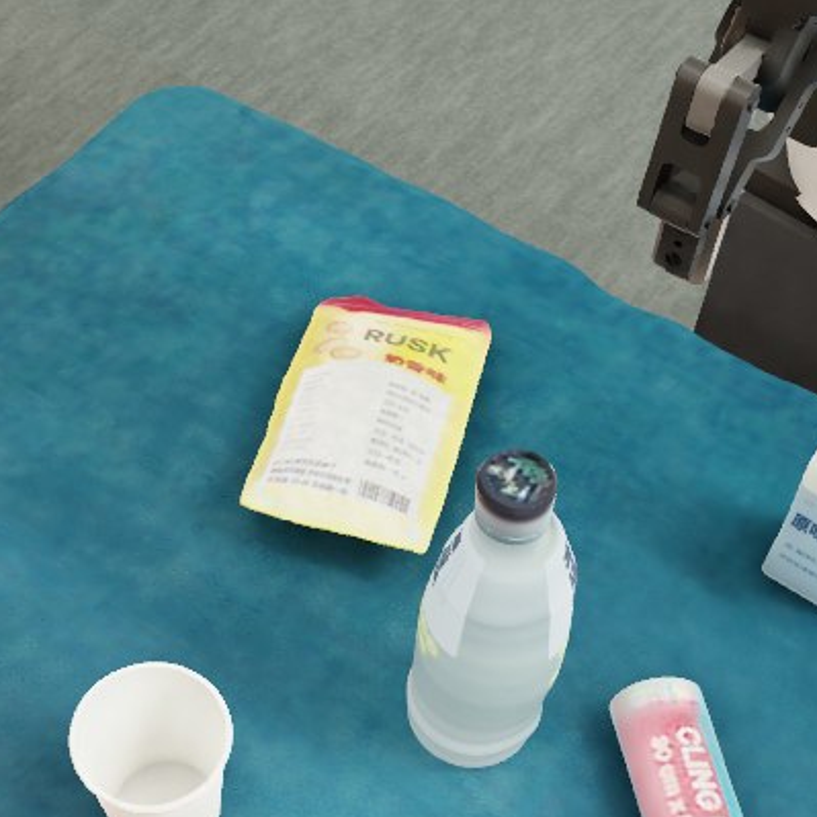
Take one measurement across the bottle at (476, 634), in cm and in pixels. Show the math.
Physical span ≈ 6.4 cm
Edges: (418, 624), (564, 650)
Span in pixels = √((564 − 418)² + (650 − 624)²) = 148 px
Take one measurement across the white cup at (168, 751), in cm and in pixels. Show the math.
Physical span ≈ 6.8 cm
Edges: (98, 798), (229, 712)
Span in pixels = √((229 − 98)² + (798 − 712)²) = 157 px
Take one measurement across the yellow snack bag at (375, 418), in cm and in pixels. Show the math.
Physical span ≈ 10.4 cm
Edges: (280, 391), (460, 442)
Span in pixels = √((460 − 280)² + (442 − 391)²) = 187 px
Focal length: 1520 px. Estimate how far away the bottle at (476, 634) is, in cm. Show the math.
Distance = focal length × physical span ÷ span in pixels = 1520 × 6.4 ÷ 148 = 65.7 cm
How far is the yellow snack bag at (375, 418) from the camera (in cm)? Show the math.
Distance = focal length × physical span ÷ span in pixels = 1520 × 10.4 ÷ 187 = 84.5 cm
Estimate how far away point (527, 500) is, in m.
0.575
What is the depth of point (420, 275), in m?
0.924
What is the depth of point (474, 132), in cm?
207.7
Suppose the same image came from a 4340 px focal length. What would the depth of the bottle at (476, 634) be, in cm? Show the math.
Distance = focal length × physical span ÷ span in pixels = 4340 × 6.4 ÷ 148 = 187.7 cm
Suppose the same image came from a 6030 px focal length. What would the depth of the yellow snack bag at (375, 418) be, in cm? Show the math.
Distance = focal length × physical span ÷ span in pixels = 6030 × 10.4 ÷ 187 = 335.4 cm
